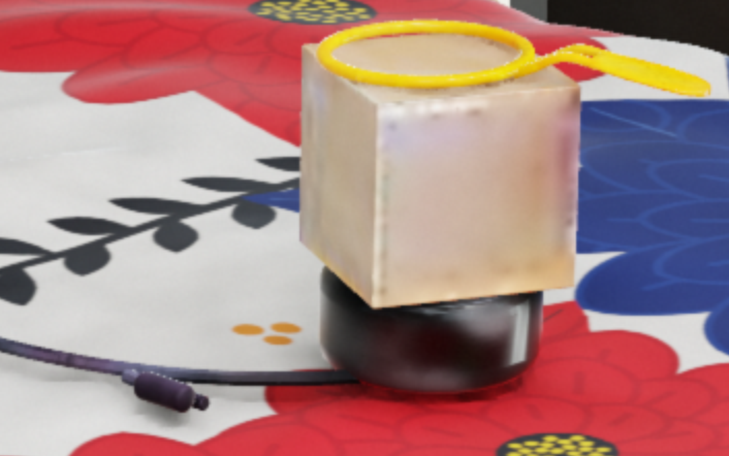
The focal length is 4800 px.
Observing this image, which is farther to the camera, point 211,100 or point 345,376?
point 211,100

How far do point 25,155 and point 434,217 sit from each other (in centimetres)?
26.0

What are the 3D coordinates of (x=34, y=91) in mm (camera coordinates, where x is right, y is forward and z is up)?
(-108, 1575, 45)

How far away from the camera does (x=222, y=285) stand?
139.6 cm

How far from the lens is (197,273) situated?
140.6 cm

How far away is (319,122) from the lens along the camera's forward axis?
51.72 inches

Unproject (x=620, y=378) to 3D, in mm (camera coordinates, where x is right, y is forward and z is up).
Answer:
(71, 1334, -42)

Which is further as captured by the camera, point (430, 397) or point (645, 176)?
point (645, 176)

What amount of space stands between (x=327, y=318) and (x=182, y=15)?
0.35 meters

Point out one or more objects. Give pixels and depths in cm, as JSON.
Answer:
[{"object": "wooden cube", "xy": [424, 164], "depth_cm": 127.9}, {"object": "yellow-orange bubble wand", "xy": [678, 83], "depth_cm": 127.2}]

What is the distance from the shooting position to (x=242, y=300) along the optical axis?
138.6 cm

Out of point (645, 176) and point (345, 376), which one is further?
point (645, 176)

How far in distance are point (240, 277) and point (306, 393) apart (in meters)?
0.09

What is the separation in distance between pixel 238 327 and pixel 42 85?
0.790 ft

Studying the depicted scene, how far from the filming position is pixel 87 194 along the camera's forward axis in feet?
4.81

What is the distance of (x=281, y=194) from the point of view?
4.850 ft

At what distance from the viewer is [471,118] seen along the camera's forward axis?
1280 mm

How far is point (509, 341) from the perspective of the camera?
130.9 centimetres
